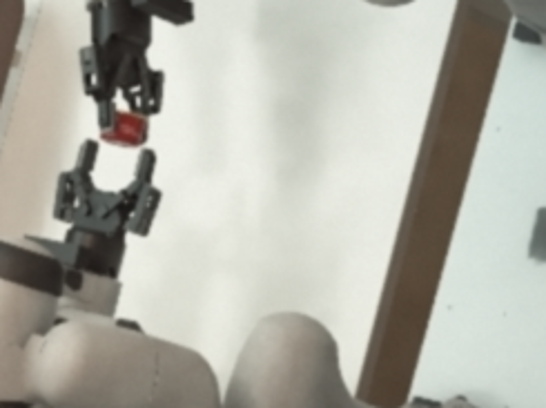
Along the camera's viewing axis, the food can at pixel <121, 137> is 14 ft out.
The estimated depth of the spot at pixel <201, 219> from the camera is 15 ft.
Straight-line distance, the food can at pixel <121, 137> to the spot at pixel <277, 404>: 2 ft.
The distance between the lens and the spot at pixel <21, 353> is 12 ft.
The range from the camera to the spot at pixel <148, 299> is 15 ft.
